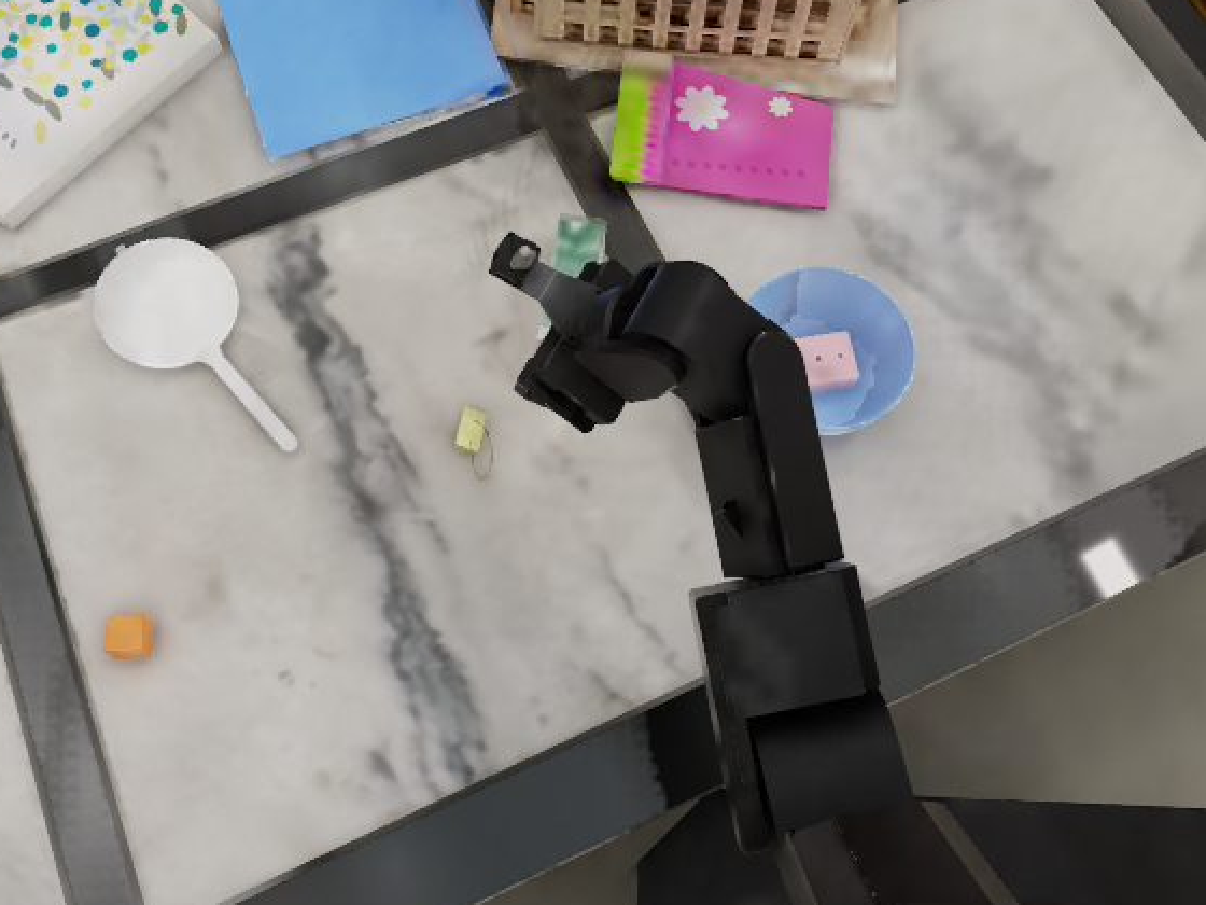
Q: What would the flat magenta pack measure tip to tip? Give it in centimeters. Digits only.
A: 20.5
